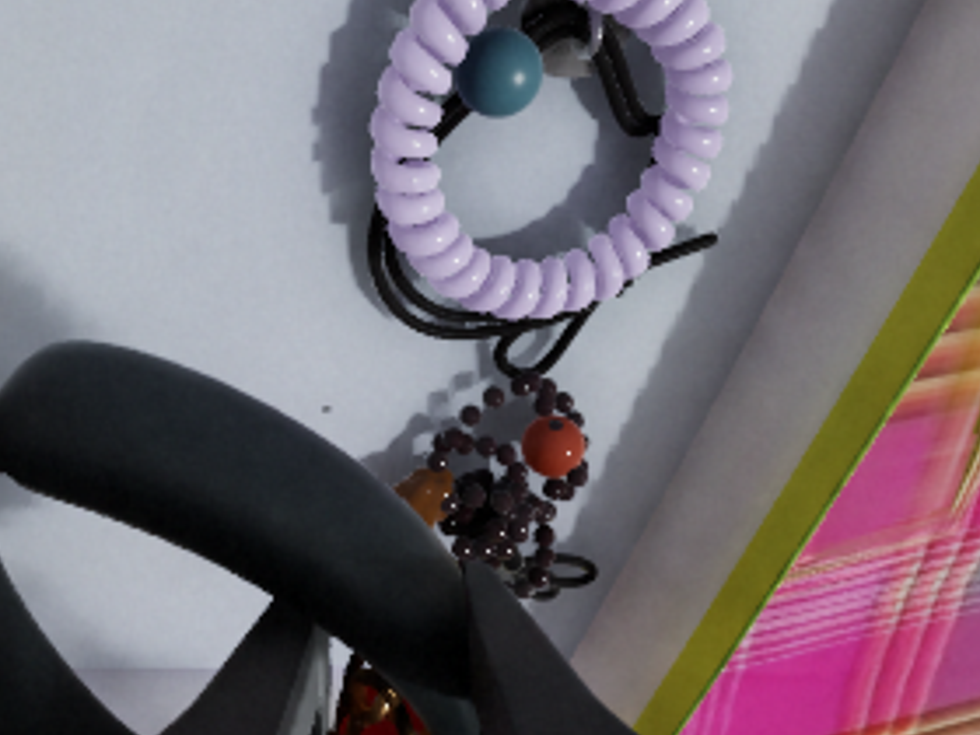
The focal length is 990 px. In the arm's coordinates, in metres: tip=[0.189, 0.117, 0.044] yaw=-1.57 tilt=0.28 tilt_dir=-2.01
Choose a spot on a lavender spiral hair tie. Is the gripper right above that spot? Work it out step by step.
Lavender spiral hair tie: at (677, 19)
Spot straight below the gripper: (302, 333)
Gap right in the image ≈ 0.051 m
Gap up in the image ≈ 0.049 m
Image right, in the arm's axes = (cos(yaw), sin(yaw)) = (cos(-1.57), sin(-1.57)) = (0.001, -1.000)
Image up, in the arm's axes = (-sin(yaw), cos(yaw)) = (1.000, 0.001)
Move = gap right × image right + gap up × image up = 0.051 × (0.001, -1.000) + 0.049 × (1.000, 0.001) = (0.049, -0.051) m
Goal = tip + move = (0.189, 0.117) + (0.049, -0.051) = (0.238, 0.066) m
Distance to move = √(0.049² + (-0.051)²) = 0.071 m
Lined up (within 0.02 m)? 0.071 ≥ 0.02, so no
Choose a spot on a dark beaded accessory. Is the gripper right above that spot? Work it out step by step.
Dark beaded accessory: at (491, 540)
Spot straight below the gripper: (302, 333)
Gap right in the image ≈ 0.027 m
Gap up in the image ≈ -0.036 m
Image right, in the arm's axes = (cos(yaw), sin(yaw)) = (cos(-1.57), sin(-1.57)) = (0.001, -1.000)
Image up, in the arm's axes = (-sin(yaw), cos(yaw)) = (1.000, 0.001)
Move = gap right × image right + gap up × image up = 0.027 × (0.001, -1.000) + (-0.036) × (1.000, 0.001) = (-0.036, -0.027) m
Goal = tip + move = (0.189, 0.117) + (-0.036, -0.027) = (0.153, 0.090) m
Distance to move = √((-0.036)² + (-0.027)²) = 0.045 m
Lined up (within 0.02 m)? 0.045 ≥ 0.02, so no
